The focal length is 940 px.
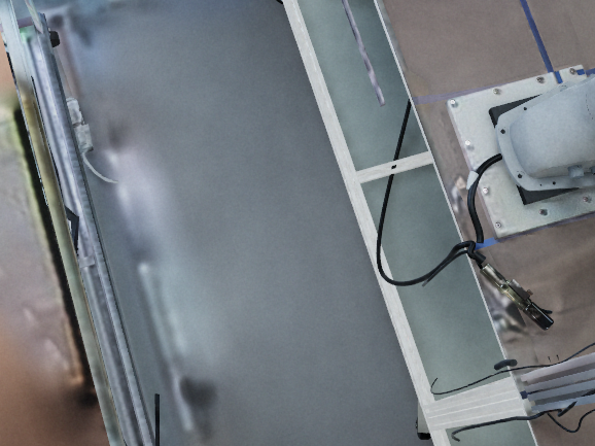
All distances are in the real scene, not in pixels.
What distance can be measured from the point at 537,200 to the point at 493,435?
82.7cm

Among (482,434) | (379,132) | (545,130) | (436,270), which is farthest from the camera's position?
(379,132)

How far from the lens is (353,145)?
230.4 cm

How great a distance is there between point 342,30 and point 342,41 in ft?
0.10

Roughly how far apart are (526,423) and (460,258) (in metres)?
0.41

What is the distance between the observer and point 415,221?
226.9 centimetres

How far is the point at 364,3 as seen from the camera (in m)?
2.40

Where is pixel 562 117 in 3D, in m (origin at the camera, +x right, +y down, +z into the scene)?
(0.413, -0.163, 1.454)

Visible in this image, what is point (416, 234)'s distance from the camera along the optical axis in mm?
2261

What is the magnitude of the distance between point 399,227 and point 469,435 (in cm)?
51.3

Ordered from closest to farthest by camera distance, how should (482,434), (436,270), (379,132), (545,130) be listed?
1. (545,130)
2. (436,270)
3. (482,434)
4. (379,132)

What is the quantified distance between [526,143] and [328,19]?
3.348 feet

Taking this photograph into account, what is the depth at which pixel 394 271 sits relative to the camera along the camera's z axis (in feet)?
7.33

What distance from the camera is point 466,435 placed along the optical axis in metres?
2.15

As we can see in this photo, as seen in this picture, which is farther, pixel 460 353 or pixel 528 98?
pixel 460 353

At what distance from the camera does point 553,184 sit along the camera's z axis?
4.987 feet

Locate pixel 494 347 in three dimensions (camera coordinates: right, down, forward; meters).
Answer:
(0.466, 0.294, 2.208)

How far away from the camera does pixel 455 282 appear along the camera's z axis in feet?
7.35

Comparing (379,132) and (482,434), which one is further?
(379,132)

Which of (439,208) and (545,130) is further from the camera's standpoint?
(439,208)

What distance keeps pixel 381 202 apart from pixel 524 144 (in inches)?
31.53

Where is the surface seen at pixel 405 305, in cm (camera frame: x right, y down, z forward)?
(25.5, 19.5, 221.4)

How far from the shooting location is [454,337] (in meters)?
2.21
